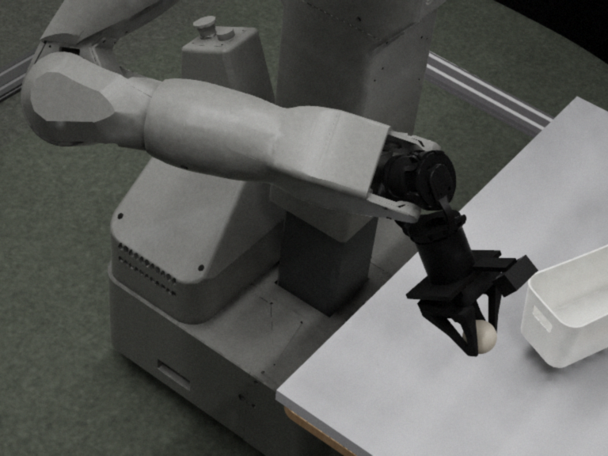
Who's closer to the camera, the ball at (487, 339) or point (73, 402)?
the ball at (487, 339)
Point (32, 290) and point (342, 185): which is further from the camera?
point (32, 290)
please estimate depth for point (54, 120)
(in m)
approximately 1.45 m
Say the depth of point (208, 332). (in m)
approximately 2.10 m
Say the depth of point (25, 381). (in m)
approximately 2.30 m
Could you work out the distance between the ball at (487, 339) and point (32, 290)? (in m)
approximately 1.27 m
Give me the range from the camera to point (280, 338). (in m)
approximately 2.11 m
